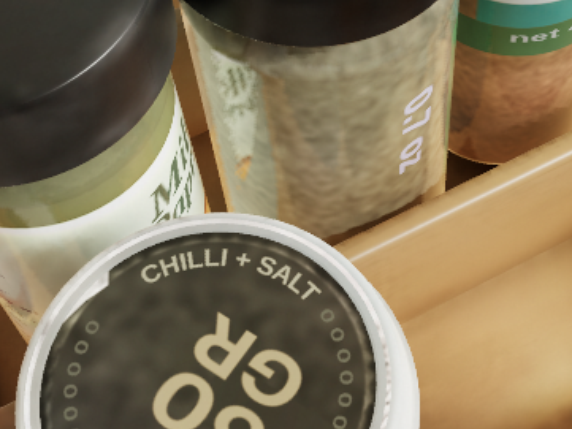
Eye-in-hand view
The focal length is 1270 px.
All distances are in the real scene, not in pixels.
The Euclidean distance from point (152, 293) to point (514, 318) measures 11 cm.
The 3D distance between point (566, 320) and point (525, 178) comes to 4 cm.
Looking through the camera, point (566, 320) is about 26 cm away.
